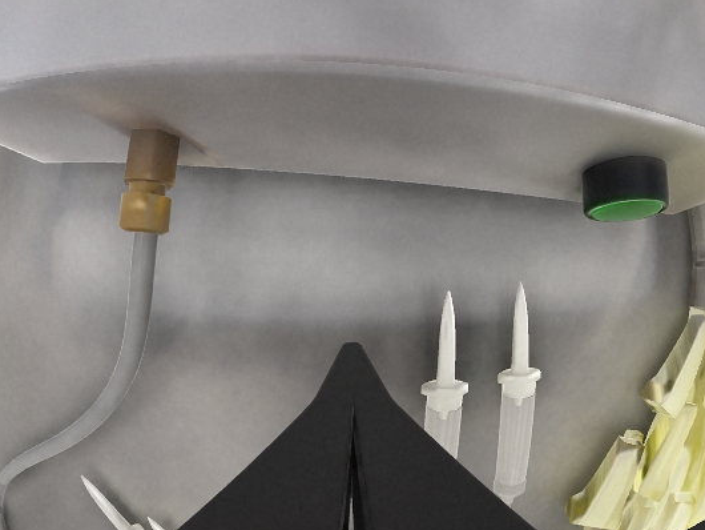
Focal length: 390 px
### In the picture from the camera on the wrist, what's the up/down difference between point [45, 338] and the gripper's direction line (cm)? Return JSON. Use signs: + is up.
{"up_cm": -1.8}

### For point [45, 338], what's the left/right correction for the gripper (cm)? Return JSON. Positive means right.
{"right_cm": -12.4}

### What is the two-direction offset between the gripper axis and point [639, 229] (cm)? Return JSON. Use signs: + is right and up.
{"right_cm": 11.7, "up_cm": 2.4}

